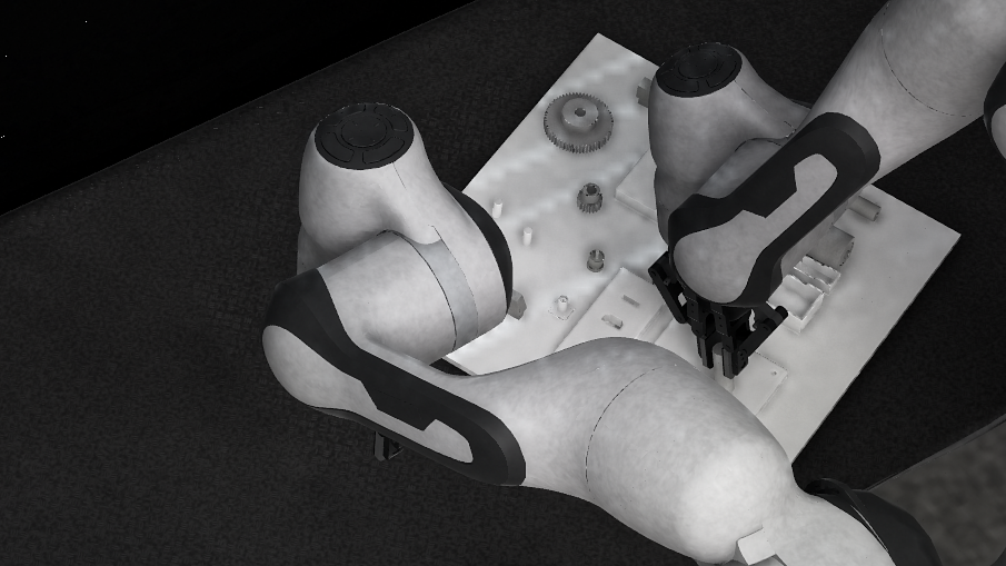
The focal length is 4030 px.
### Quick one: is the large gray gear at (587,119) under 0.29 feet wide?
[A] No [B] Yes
B

